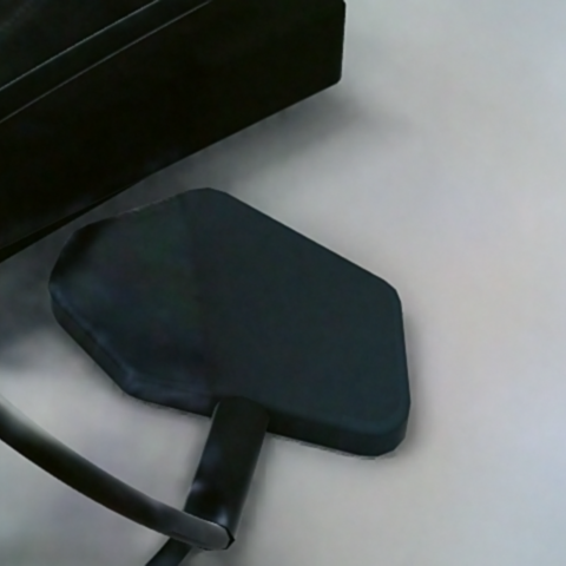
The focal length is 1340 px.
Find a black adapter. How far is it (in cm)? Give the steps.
Location: (321, 318)
Opposite edges: (55, 263), (406, 353)
Size in the image = sqrt((406 - 55)**2 + (353 - 263)**2) = 362 px
Real size ~ 9.8 cm
Depth = focal length * real size / size in the image = 1340 * 9.8 / 362 = 36.3 cm
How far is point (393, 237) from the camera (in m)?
0.400
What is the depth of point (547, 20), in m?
0.481
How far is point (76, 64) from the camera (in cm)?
33.9
